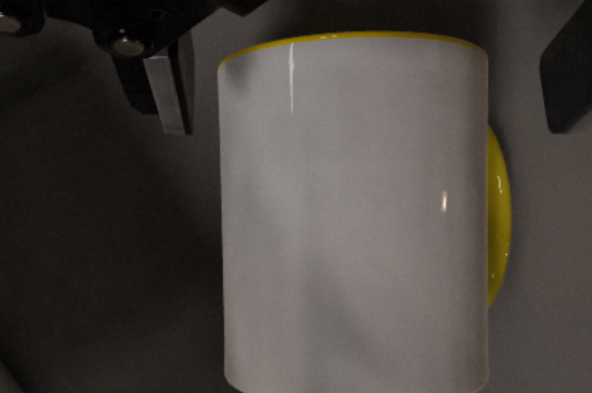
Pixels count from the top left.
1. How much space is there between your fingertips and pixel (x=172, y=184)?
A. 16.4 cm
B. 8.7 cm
B
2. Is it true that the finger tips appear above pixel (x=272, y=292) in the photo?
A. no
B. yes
B
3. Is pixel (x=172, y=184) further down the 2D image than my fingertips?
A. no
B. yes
B
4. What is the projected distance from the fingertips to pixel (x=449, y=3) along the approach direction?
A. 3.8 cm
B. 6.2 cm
B
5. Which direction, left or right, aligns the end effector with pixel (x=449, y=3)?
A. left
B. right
B
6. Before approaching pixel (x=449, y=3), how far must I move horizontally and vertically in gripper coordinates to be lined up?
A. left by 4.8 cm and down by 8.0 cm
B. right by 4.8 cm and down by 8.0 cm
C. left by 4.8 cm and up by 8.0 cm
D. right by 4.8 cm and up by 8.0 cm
D
